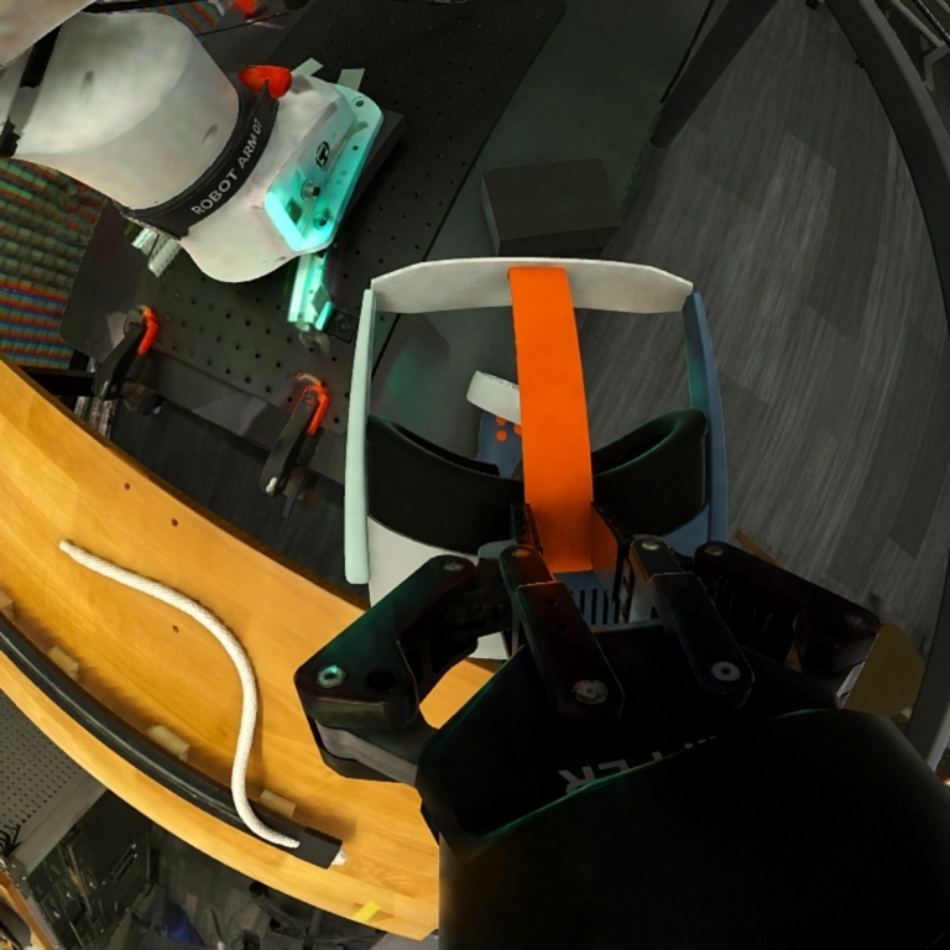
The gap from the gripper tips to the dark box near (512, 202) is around 305 millimeters.
